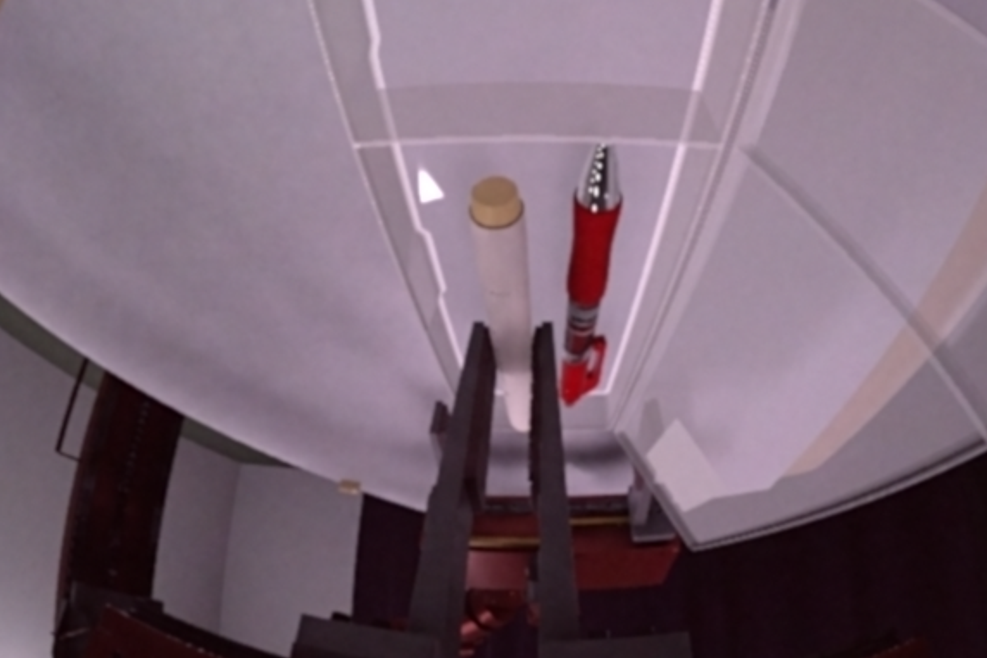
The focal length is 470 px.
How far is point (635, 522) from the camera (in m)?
0.25
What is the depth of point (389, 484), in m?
0.47
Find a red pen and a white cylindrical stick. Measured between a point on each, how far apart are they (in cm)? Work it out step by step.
Red pen: pixel (597, 206), depth ≈ 10.2 cm
White cylindrical stick: pixel (494, 197), depth ≈ 8.9 cm
Difference across the image ≈ 2.1 cm
Depth difference = 10.2 − 8.9 = 1.3 cm
Total distance = √(difference across the image² + depth difference²) = √(2.1² + 1.3²) = 2.5 cm
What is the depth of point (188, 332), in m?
0.18
